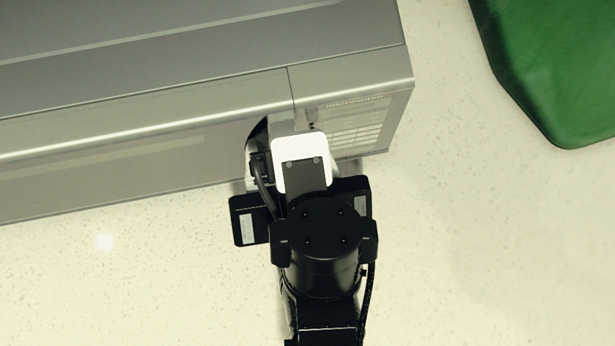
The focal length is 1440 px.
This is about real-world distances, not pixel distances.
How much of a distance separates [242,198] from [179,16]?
15.2 centimetres

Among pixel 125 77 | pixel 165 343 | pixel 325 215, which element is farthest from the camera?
pixel 165 343

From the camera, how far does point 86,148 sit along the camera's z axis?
3.674ft

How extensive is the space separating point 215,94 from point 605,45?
48.3 cm

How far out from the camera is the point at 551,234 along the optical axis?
1405 millimetres

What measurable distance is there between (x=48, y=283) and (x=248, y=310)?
19.3 cm

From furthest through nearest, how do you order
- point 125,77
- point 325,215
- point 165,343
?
1. point 165,343
2. point 125,77
3. point 325,215

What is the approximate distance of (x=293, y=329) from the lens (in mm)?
1069

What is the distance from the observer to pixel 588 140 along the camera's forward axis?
1.414 metres

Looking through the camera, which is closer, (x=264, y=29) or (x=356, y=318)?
(x=356, y=318)

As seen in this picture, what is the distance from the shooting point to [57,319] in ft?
4.513

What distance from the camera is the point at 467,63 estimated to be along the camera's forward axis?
4.708ft

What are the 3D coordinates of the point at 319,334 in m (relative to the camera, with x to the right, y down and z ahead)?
(0.009, 0.116, 1.036)

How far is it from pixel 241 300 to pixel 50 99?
0.346 metres

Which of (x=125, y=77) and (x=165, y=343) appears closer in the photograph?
(x=125, y=77)

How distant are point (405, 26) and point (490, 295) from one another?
0.280m

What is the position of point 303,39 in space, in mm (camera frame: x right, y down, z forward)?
(-3, -105, 1136)

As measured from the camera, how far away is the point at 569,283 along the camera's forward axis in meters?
1.396

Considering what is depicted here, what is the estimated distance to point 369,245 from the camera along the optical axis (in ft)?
3.360

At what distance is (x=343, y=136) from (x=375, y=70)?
15.2cm

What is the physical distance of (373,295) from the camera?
138.9cm

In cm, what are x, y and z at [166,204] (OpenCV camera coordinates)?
(-13.7, 3.1, 139.9)

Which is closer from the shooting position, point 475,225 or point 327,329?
point 327,329
